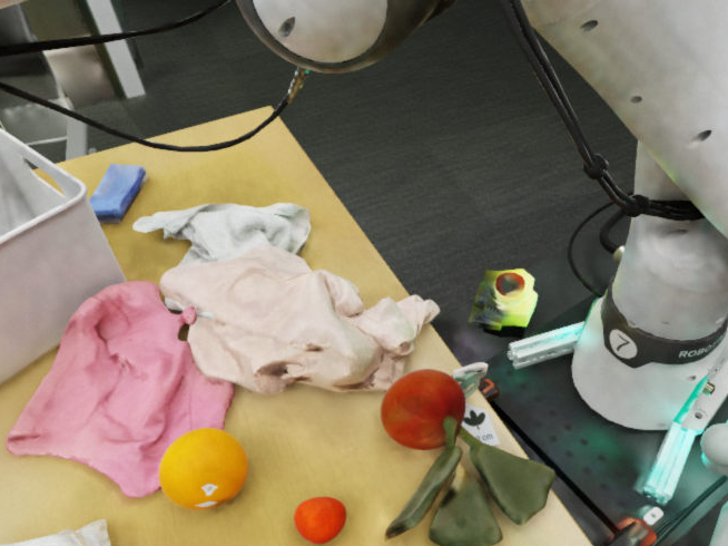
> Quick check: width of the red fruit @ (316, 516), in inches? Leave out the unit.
1.8
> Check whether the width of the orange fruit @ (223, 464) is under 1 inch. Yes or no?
No.
